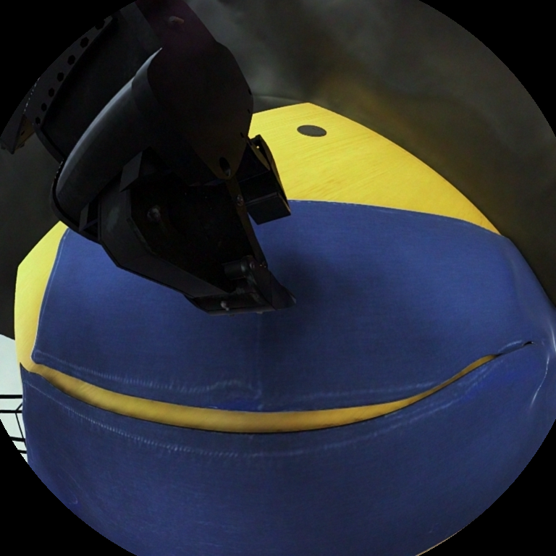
closer one? the point at (x=163, y=349) / the point at (x=373, y=169) -> the point at (x=163, y=349)
I'd like the distance from the camera to the point at (x=337, y=168). -> about 0.283 m
At what distance from the camera does the point at (x=364, y=256) appear? -> about 0.203 m
depth of the point at (x=357, y=284) -> about 0.190 m
Does the point at (x=146, y=352) lie beyond 0.3 m of the camera? Answer yes or no. -> no
Straight-line distance, the point at (x=352, y=508) to the point at (x=163, y=349)? -> about 0.215 m
What's the z-distance of the point at (x=352, y=508) from the camera? -> about 0.095 m
In the actual world, the point at (x=364, y=256) is how far from the point at (x=373, y=169)? -> about 0.184 m
